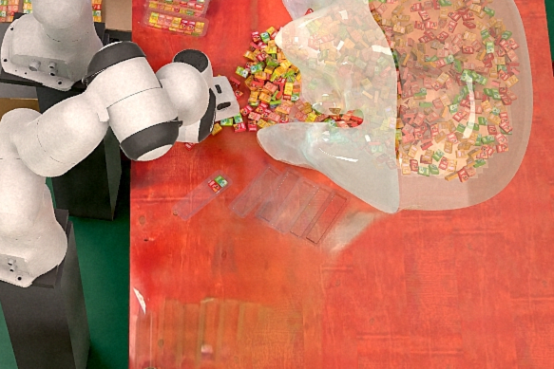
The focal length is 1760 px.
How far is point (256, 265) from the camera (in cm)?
360.9
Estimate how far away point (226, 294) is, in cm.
357.8
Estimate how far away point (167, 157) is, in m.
3.73
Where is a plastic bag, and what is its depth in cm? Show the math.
Pixel: (479, 95)
Opposite edges: (274, 39), (530, 65)
Size in pixels = √((530 − 274)² + (65 − 39)²) = 257 px
True size ≈ 56.6 cm
Depth = focal length × true size ÷ size in pixels = 1760 × 56.6 ÷ 257 = 387.6 cm
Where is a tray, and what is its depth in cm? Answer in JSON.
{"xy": [326, 191], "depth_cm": 368.3}
